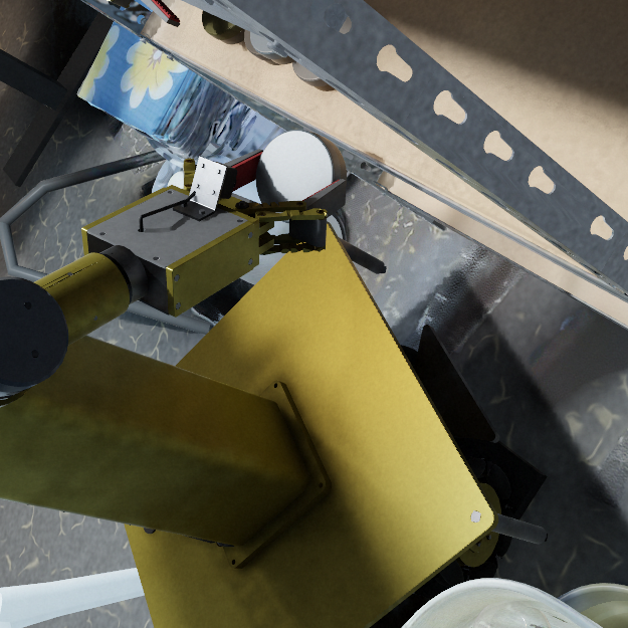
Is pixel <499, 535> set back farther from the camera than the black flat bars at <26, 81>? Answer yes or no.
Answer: no
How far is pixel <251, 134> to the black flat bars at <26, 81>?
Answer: 1.06 m
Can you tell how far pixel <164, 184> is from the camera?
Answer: 1.78 m
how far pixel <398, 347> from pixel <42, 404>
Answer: 0.44 m
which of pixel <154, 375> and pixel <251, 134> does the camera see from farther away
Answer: pixel <251, 134>
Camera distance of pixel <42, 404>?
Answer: 0.96 m
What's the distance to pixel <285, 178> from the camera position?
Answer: 0.86 m
